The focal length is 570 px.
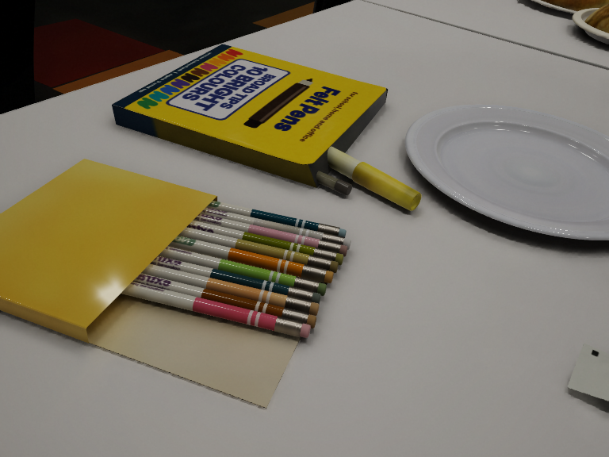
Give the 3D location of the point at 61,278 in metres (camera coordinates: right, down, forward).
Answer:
(-0.119, 0.025, 0.280)

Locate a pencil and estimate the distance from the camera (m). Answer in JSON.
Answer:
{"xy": [158, 294], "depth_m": 0.282}

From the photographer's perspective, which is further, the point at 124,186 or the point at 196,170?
the point at 196,170

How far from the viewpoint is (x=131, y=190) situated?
34.6 cm

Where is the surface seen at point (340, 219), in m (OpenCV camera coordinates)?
(0.023, -0.006, 0.361)

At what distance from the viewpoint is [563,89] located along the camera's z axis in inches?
22.85

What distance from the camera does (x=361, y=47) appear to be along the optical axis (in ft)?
2.052

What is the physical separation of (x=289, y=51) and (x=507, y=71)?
23.2 centimetres

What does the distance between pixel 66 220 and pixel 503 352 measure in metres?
0.242

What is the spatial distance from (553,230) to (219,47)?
1.117 ft

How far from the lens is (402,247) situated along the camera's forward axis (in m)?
0.344

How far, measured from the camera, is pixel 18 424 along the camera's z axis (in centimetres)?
22.8

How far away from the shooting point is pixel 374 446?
23.5cm

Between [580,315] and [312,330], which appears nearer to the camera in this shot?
[312,330]

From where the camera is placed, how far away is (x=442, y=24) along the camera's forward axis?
2.375 ft

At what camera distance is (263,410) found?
0.799 ft

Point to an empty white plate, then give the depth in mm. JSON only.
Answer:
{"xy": [499, 178], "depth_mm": 418}

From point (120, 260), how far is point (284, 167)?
136 millimetres

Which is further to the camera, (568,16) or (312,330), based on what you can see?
(568,16)
